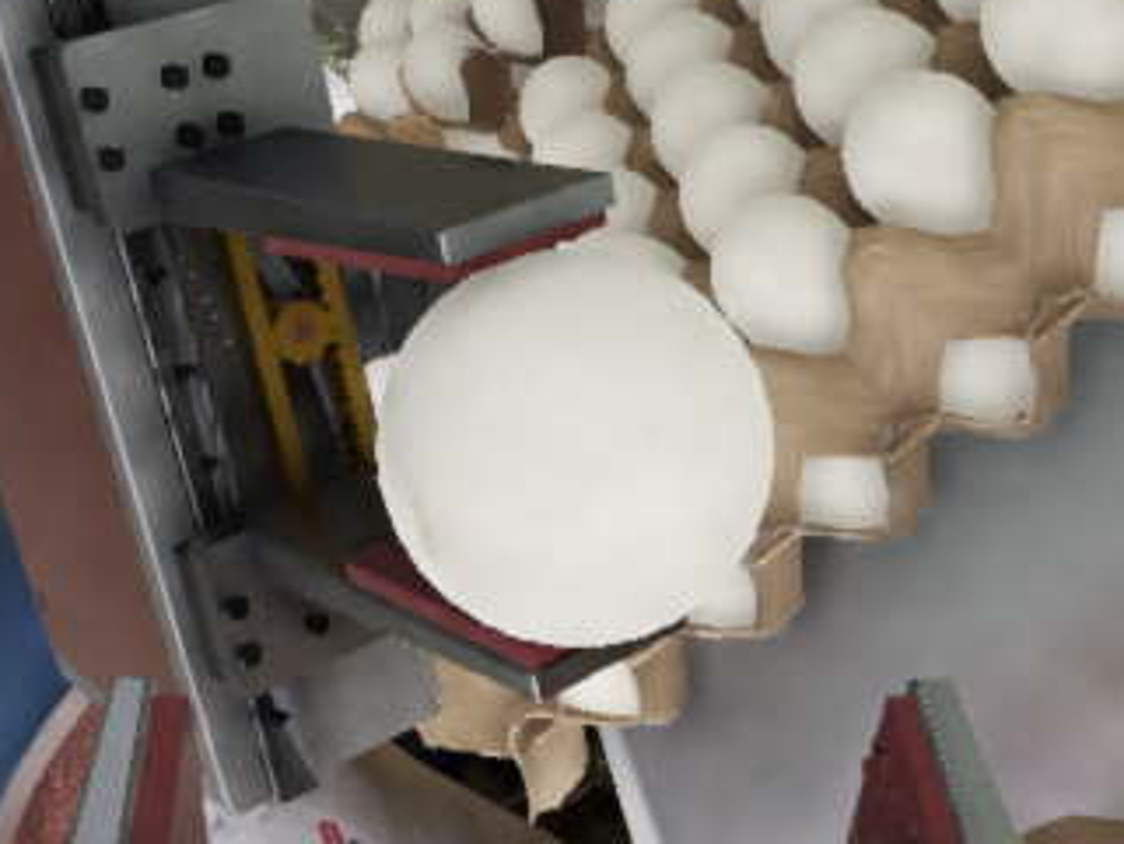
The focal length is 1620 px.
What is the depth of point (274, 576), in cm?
23.8
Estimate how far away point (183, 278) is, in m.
0.24
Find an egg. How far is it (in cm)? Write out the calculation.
Pixel: (586, 390)
Endpoints: (574, 248), (574, 647)
Span in pixels = 647 - 248 = 399 px
Real span: about 4.0 cm
Distance = focal length * real span / span in pixels = 1620 * 4.0 / 399 = 16.2 cm
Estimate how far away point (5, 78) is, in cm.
22.5
